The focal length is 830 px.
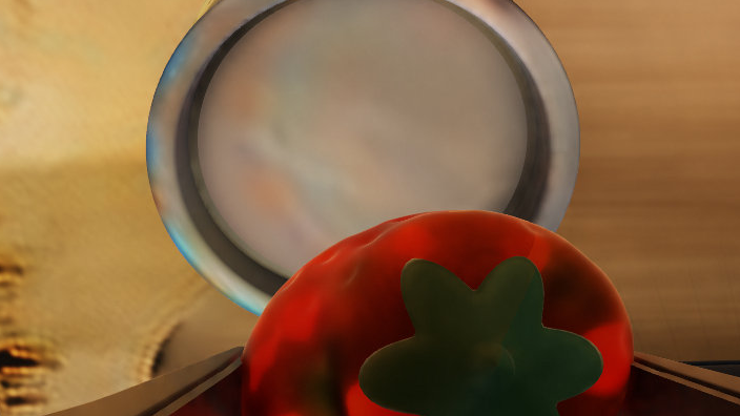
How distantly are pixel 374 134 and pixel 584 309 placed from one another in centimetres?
6.2

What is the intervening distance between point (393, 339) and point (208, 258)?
0.07 meters

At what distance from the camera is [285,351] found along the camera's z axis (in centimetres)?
7.7

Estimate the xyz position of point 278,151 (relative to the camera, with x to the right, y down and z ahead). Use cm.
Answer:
(-1.5, -0.9, 13.4)

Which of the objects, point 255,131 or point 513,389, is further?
point 255,131

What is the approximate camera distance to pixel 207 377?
0.07m

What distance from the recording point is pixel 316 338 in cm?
7.5

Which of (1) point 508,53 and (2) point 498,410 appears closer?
(2) point 498,410

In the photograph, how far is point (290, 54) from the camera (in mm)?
125

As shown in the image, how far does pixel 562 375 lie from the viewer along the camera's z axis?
0.07 m

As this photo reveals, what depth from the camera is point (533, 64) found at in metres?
0.12

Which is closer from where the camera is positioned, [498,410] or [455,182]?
[498,410]

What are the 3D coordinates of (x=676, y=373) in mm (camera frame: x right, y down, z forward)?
(27, 14, 72)

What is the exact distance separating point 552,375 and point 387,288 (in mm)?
17

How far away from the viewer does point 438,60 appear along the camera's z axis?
0.13 m

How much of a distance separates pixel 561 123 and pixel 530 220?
0.059 ft

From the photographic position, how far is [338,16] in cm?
12.3

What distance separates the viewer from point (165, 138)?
124 mm

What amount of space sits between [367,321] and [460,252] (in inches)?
0.42

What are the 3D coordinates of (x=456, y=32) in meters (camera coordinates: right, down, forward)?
(0.013, -0.026, 0.125)
